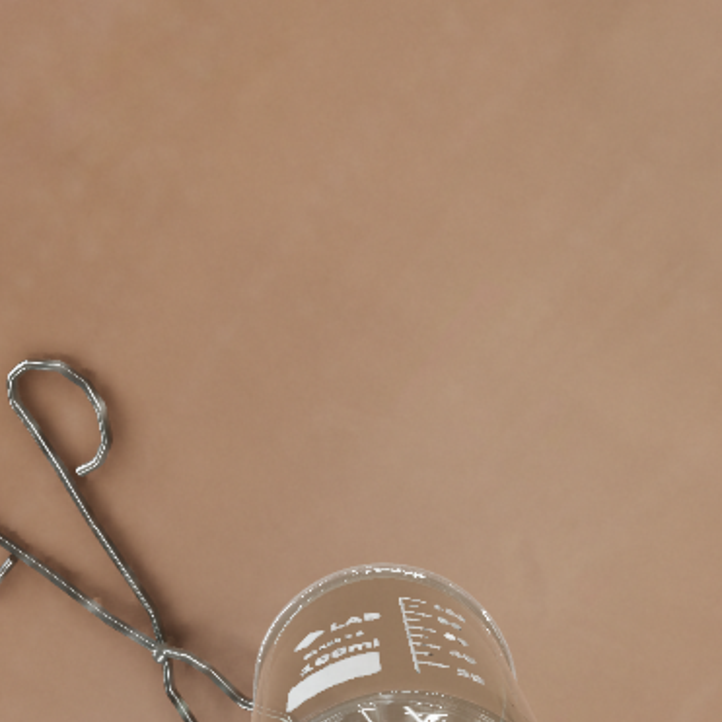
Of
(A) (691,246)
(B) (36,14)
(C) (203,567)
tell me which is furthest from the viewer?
(C) (203,567)

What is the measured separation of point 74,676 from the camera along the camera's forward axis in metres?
0.40

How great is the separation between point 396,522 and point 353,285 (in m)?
0.09

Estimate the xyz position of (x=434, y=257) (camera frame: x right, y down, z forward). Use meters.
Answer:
(0.024, -0.033, 0.316)

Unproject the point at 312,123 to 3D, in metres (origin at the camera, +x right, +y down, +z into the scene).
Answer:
(-0.016, -0.077, 0.314)

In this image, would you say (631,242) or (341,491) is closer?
(631,242)

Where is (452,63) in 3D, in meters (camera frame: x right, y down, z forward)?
(0.028, -0.091, 0.299)

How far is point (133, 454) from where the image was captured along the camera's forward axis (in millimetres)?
363

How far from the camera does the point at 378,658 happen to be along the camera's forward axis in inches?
5.74

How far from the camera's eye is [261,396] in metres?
0.34

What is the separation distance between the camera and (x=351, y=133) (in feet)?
1.02

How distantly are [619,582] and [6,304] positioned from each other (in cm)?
24.1

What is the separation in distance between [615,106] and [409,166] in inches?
2.55

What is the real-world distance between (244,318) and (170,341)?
3.0 centimetres

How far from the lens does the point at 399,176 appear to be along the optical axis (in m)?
0.31

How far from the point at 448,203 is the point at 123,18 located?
124 millimetres

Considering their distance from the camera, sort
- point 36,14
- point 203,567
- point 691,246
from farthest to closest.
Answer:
point 203,567 > point 36,14 > point 691,246

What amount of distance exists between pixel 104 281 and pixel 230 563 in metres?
0.12

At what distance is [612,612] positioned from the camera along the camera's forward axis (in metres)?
0.34

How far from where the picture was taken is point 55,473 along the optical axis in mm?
373

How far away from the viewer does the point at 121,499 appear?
369 mm

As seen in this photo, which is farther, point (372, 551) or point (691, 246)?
point (372, 551)
